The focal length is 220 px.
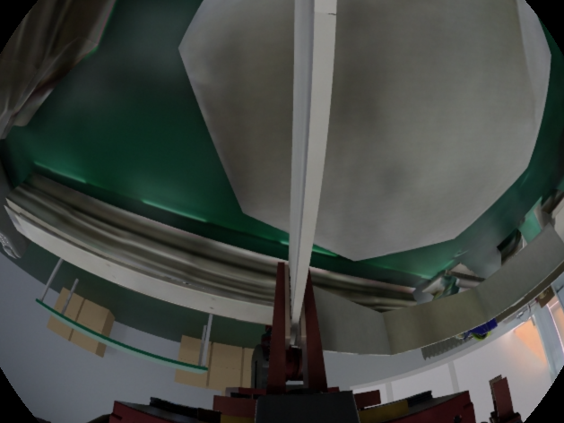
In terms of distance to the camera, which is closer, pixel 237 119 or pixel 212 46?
pixel 212 46

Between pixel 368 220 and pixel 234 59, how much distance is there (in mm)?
177

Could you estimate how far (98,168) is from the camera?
0.532 feet

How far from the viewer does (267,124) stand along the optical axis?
0.14 metres

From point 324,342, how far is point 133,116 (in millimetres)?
219

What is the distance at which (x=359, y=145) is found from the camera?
15.2cm

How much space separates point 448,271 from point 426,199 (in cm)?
19.7

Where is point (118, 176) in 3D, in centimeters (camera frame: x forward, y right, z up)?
(17.0, -15.6, 3.3)

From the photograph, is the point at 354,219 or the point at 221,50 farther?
the point at 354,219

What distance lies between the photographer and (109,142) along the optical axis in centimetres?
14.5

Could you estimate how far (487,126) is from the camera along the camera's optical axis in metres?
0.13

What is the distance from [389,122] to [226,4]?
134mm

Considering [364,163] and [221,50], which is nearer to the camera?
[221,50]

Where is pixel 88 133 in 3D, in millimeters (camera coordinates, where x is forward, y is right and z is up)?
(137, -174, 69)

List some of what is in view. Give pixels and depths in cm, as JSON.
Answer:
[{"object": "long cardboard strip", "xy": [345, 330], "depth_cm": 15.7}]

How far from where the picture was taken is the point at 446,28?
3.28 inches

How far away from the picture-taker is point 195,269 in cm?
19.6

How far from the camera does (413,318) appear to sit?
204mm
